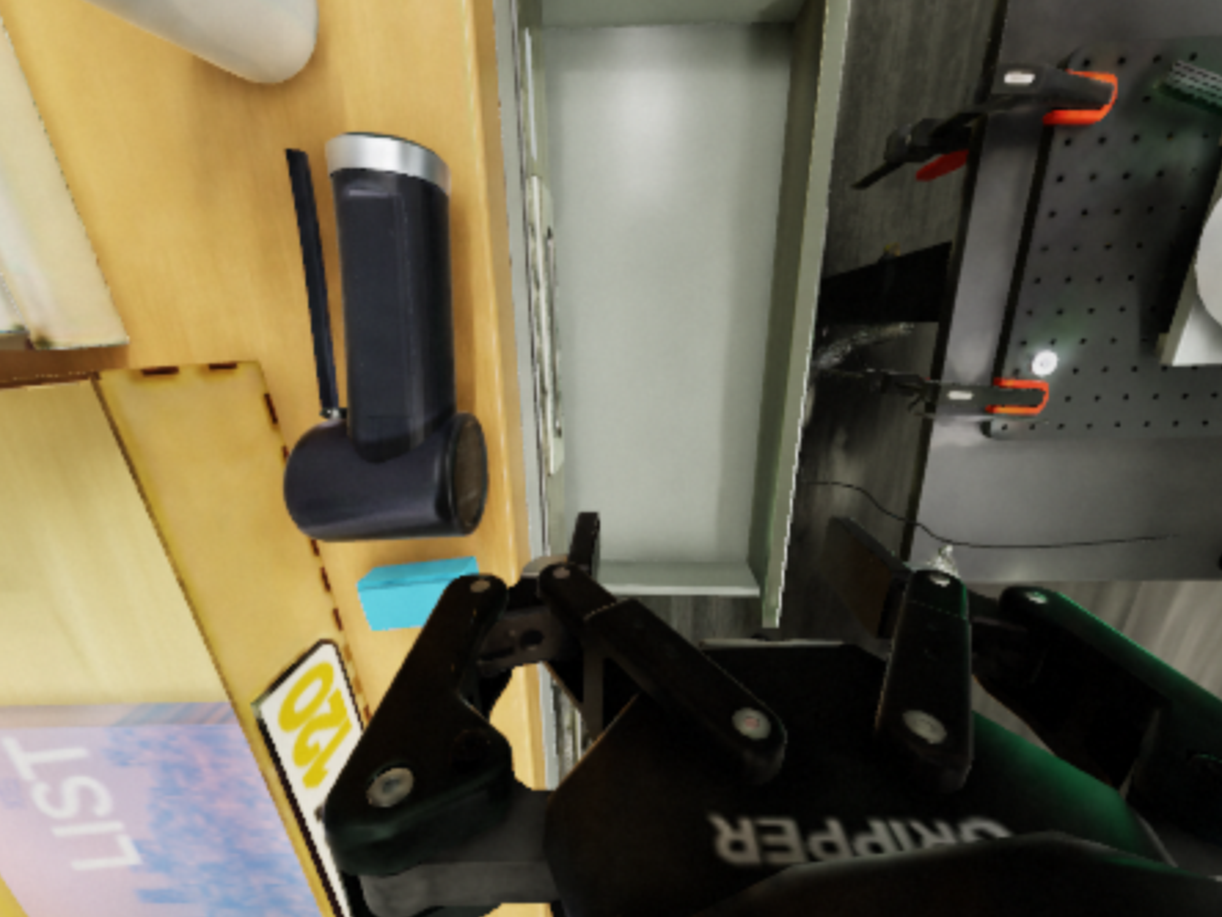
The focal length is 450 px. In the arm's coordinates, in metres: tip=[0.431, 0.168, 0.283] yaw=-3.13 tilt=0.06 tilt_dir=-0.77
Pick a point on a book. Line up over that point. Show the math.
Book: at (12, 147)
Where the gripper would land: (662, 400)
Error right in the picture ≈ -0.310 m
Error up in the picture ≈ 0.139 m
Picture right, in the arm's axes = (cos(yaw), sin(yaw)) = (cos(-3.13), sin(-3.13)) = (-1.000, -0.012)
Picture up, in the arm's axes = (-sin(yaw), cos(yaw)) = (0.012, -1.000)
Move = error right × picture right + error up × picture up = -0.310 × (-1.000, -0.012) + 0.139 × (0.012, -1.000) = (0.312, -0.135) m
New position = tip + move = (0.431, 0.168) + (0.312, -0.135) = (0.743, 0.033) m
Length of the move = √(0.312² + (-0.135)²) = 0.340 m
Lined up before moving (within 0.02 m)? 0.340 ≥ 0.02, so no
